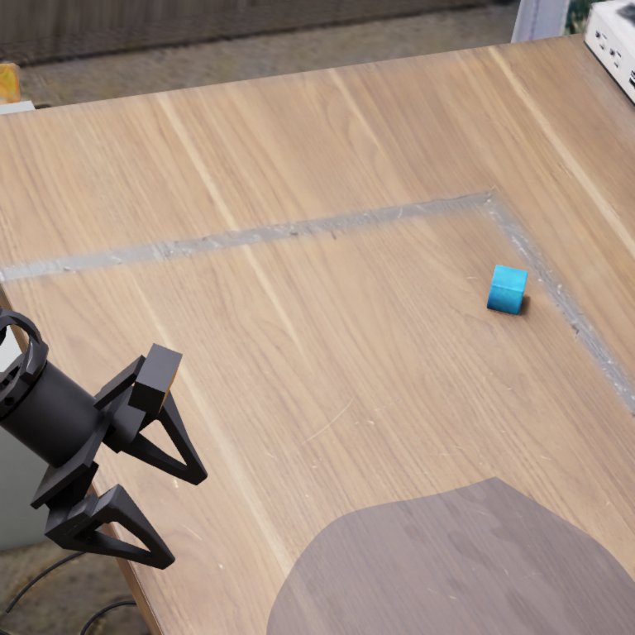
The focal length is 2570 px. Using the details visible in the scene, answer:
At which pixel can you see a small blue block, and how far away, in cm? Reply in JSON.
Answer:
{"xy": [503, 301], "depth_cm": 221.3}

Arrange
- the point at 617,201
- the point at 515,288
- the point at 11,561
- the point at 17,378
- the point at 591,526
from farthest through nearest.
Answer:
the point at 11,561 > the point at 617,201 > the point at 515,288 > the point at 591,526 > the point at 17,378

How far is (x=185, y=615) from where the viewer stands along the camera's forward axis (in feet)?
6.287

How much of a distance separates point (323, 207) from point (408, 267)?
0.343ft

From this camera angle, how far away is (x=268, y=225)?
227.5 cm

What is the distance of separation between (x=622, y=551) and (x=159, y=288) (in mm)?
463

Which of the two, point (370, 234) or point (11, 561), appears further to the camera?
point (11, 561)

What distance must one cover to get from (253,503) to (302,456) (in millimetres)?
69

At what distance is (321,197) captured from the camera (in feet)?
7.590

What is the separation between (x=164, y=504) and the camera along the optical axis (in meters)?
2.000

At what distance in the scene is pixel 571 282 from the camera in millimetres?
2264

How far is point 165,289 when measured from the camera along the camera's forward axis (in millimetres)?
2193

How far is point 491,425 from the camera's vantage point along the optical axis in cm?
211.2

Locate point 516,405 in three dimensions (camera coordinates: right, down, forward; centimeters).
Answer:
(16.5, 7.3, 213.4)

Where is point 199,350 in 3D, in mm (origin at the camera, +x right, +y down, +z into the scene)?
(-98, 28, 2139)

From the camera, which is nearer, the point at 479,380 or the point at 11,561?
the point at 479,380

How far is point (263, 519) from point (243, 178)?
428mm

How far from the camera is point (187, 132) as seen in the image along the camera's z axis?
93.00 inches
